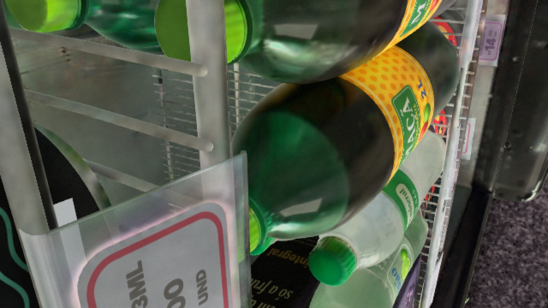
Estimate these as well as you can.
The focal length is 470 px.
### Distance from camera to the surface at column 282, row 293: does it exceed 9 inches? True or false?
true

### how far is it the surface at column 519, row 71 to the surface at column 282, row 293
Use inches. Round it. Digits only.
21

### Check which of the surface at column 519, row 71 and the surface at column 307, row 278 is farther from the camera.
surface at column 519, row 71

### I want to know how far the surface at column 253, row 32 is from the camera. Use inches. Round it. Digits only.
7

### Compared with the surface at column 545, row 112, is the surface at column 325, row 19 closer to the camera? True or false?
true

